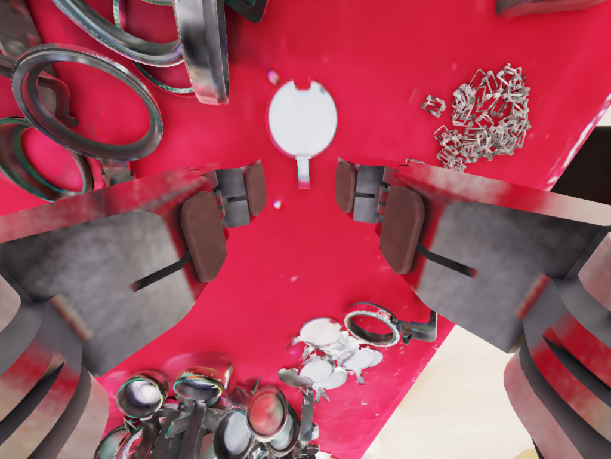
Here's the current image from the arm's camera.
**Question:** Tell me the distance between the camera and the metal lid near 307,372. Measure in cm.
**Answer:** 30.0

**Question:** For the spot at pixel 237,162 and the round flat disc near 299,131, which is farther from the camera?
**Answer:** round flat disc near 299,131

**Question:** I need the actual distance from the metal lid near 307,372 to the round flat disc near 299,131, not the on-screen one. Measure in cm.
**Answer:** 33.3

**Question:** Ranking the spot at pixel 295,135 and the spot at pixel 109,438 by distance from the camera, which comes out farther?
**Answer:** spot at pixel 109,438

